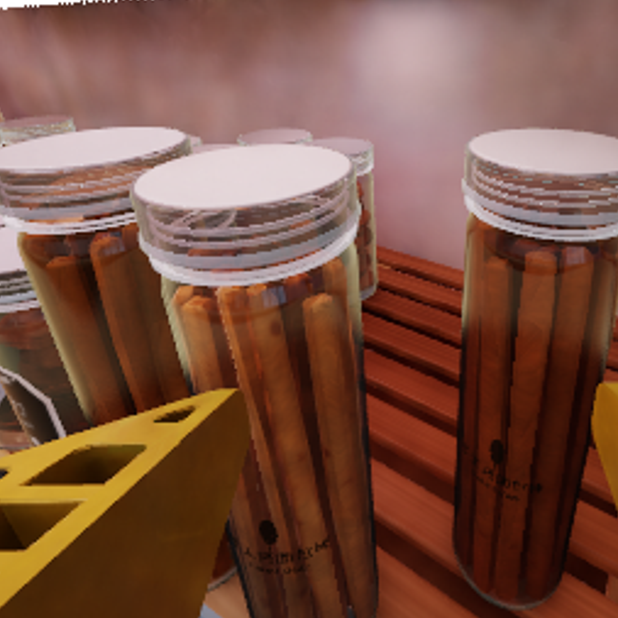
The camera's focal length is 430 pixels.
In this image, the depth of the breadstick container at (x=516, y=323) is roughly 4.8 inches.
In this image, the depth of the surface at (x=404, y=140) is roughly 16.7 inches.
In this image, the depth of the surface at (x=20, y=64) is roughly 40.0 inches.
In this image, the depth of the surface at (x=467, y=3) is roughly 11.8 inches.
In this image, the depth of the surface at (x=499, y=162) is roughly 4.0 inches.
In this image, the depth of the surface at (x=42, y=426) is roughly 10.8 inches.
